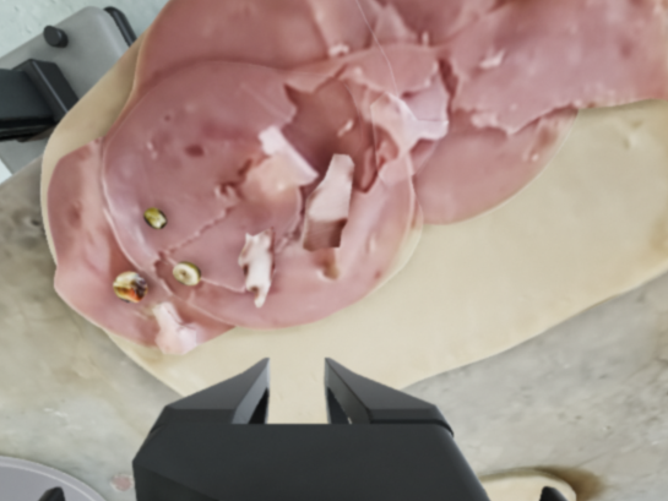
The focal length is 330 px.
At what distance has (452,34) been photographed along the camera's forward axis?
0.146 meters

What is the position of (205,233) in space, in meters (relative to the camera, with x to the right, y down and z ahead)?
(-0.068, -0.009, 0.163)

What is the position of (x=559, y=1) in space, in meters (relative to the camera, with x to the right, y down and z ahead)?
(0.086, -0.097, 0.147)

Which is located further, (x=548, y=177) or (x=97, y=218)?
(x=548, y=177)

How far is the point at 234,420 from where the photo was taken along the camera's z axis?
2.95 inches

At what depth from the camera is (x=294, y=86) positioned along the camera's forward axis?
0.143 m

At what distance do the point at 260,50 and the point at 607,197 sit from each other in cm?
18.5

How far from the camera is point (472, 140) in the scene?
6.55 inches

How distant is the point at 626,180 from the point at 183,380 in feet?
0.909

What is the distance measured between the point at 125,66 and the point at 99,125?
29 mm

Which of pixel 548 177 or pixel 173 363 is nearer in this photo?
pixel 548 177

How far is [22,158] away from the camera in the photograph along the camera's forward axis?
792 millimetres

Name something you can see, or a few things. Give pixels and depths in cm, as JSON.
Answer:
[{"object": "large dough sheet", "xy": [624, 227], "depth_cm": 19.8}, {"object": "ham strip", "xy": [330, 221], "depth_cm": 16.6}]

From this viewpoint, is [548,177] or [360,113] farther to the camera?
[548,177]

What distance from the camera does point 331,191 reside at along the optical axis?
0.513 ft

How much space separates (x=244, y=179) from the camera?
155 mm

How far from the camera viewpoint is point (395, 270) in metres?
0.188

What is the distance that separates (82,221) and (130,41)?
924mm
